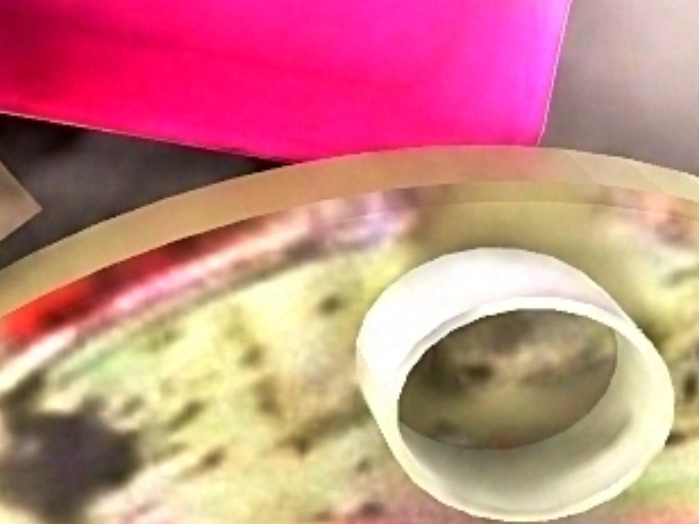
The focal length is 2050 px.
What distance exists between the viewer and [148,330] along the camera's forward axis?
23.9cm

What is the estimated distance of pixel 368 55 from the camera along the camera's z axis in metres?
0.28

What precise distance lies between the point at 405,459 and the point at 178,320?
0.03m

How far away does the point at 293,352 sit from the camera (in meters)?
0.24

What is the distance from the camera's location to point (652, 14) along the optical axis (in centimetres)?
29.1

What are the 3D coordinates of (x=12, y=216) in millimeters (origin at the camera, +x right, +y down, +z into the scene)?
(-40, -5, 250)

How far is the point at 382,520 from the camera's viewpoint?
253 millimetres

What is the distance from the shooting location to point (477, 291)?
230 mm

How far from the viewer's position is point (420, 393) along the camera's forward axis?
0.814 ft

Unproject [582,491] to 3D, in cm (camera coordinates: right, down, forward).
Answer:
(2.7, 2.7, 23.8)

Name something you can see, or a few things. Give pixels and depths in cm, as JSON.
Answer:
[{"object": "ring", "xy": [520, 479], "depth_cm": 24.4}]

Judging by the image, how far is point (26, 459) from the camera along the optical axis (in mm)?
241
